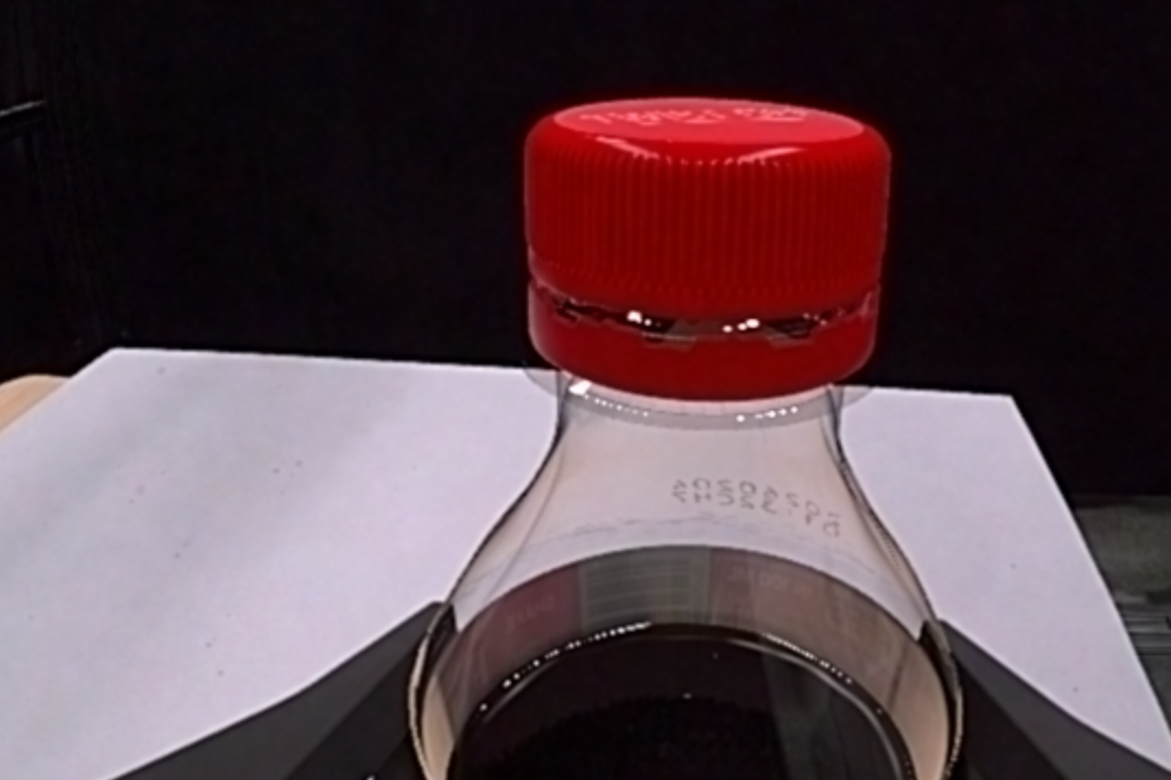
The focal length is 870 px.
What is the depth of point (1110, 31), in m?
1.081
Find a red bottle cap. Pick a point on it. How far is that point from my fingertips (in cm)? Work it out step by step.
Where the fingertips would meet: pixel (687, 650), depth: about 11.2 cm
Red bottle cap: pixel (743, 178), depth: about 5.6 cm
Forward = object depth - fingertip depth = 5.6 - 11.2 = -5.6 cm
Right of the fingertips: about 0.2 cm
Down from the fingertips: about -4.8 cm
Total distance = sqrt(forward^2 + right^2 + down^2) = sqrt((-5.6)^2 + 0.2^2 + (-4.8)^2) = 7.4 cm
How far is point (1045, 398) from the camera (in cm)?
135.6
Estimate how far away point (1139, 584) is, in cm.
128.2
